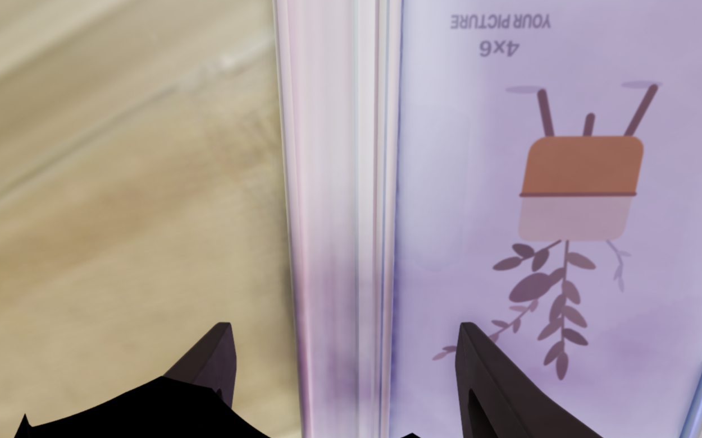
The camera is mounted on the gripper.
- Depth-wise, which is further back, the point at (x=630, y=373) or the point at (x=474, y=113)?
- the point at (x=630, y=373)
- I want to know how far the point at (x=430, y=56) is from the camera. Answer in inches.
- The point at (x=430, y=56) sits about 4.8in away.
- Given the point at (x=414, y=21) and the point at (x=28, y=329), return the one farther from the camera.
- The point at (x=28, y=329), by depth.
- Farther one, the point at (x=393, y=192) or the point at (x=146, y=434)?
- The point at (x=393, y=192) is further.
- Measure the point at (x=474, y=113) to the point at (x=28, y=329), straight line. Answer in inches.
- About 5.8in apart.
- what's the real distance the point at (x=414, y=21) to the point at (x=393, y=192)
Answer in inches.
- Around 1.6in, point to point.
